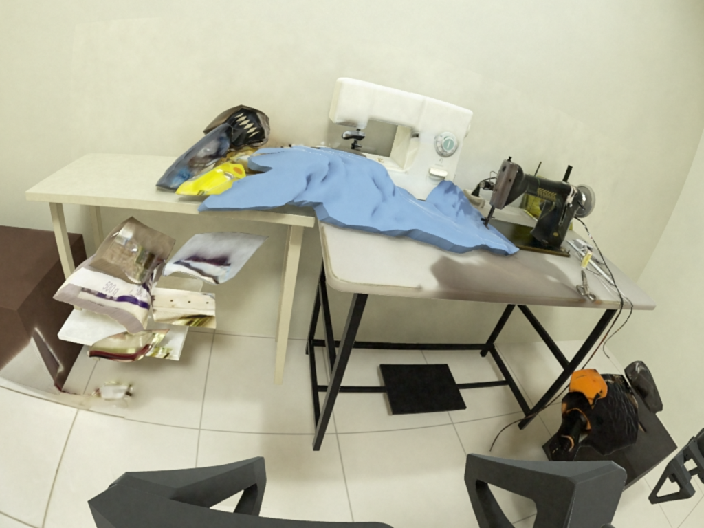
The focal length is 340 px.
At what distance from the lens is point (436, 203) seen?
2.959 ft

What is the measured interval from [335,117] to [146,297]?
654mm

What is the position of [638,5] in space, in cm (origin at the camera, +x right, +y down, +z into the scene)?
(119.5, -108.0, 75.1)

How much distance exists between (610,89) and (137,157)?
1751 mm

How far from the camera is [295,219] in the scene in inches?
28.84

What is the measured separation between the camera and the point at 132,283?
71.3 centimetres

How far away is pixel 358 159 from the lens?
2.501 feet

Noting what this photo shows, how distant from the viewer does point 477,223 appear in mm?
886

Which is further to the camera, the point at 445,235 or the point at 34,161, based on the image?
the point at 34,161

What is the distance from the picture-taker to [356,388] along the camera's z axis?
114.3 centimetres

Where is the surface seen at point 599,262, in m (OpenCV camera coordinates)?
(0.818, -0.006, 0.920)

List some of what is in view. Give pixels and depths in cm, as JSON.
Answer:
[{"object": "black sewing machine", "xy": [564, 208], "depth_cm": 83.4}, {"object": "white sewing machine", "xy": [413, 167], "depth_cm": 89.8}, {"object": "packet", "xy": [86, 291], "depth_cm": 65.9}, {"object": "light blue fabric", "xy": [441, 218], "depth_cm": 78.5}]

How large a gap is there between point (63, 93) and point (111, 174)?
1.417 ft

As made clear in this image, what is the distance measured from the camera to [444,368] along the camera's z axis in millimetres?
1303

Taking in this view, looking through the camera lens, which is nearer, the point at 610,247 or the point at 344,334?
the point at 344,334

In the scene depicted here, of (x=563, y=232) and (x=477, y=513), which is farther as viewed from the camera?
(x=563, y=232)

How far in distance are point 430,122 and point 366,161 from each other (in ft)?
0.77

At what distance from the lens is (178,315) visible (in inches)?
30.53
